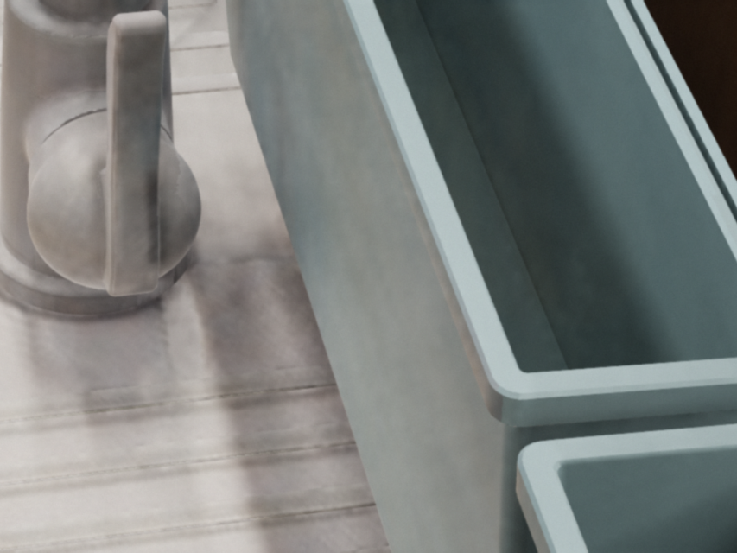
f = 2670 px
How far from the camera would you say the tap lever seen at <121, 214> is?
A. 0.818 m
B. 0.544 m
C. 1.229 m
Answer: B. 0.544 m
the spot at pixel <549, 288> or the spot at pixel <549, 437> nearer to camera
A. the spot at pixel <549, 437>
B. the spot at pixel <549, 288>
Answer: A. the spot at pixel <549, 437>
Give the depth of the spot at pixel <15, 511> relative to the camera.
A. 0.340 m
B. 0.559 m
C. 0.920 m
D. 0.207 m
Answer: B. 0.559 m
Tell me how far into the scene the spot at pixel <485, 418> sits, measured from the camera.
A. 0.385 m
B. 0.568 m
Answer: A. 0.385 m
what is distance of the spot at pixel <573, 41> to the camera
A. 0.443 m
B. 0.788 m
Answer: A. 0.443 m
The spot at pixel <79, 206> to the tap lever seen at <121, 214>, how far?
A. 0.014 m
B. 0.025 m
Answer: A. 0.014 m
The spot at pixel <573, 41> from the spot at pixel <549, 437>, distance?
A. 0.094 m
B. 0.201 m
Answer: A. 0.094 m
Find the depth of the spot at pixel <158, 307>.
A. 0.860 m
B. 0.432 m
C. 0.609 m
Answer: C. 0.609 m
